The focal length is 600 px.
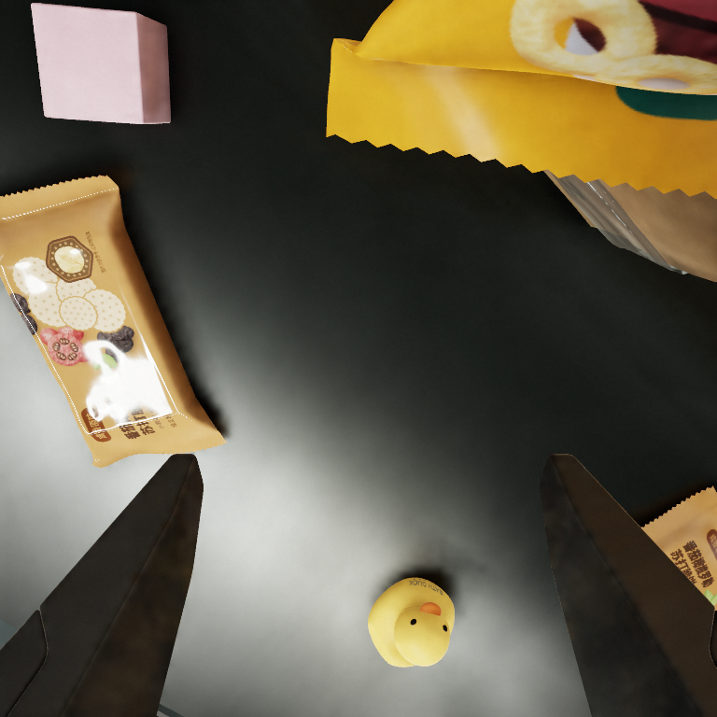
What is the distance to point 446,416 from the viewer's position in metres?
0.294

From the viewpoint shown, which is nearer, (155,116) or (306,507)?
(155,116)

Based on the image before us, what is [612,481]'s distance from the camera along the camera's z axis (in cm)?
30.8

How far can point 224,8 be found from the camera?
0.746 feet

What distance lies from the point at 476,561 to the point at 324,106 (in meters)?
0.242

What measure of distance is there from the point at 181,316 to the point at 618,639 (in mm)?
230

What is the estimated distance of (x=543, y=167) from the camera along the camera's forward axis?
0.302ft

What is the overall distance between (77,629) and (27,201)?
21.7 cm

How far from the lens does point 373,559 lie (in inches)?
12.85

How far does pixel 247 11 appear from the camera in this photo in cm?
22.8

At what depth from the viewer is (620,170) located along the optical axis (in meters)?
0.091

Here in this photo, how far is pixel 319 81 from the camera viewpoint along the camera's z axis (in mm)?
237

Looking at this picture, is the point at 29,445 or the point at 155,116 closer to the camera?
the point at 155,116

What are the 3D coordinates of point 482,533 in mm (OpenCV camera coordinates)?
(66, 94, 320)

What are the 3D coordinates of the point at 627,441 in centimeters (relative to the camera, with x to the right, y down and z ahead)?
(13.5, 4.1, 29.9)

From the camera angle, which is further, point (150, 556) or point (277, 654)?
point (277, 654)

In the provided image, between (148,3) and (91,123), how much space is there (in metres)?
0.051
